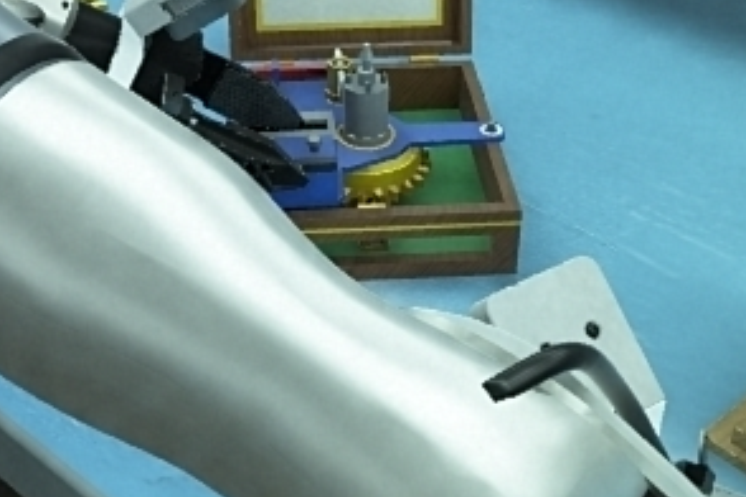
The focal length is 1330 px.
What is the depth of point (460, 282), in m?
0.707
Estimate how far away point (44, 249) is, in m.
0.251
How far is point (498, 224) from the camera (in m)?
0.691
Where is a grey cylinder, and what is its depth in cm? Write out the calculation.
Position in the image: (364, 105)
Endpoints: (365, 43), (365, 146)
Size in the image = 146 - 43 = 103 px
Actual size ≈ 5.8 cm
Depth = focal length * actual size / size in the image = 1330 * 5.8 / 103 = 74.9 cm
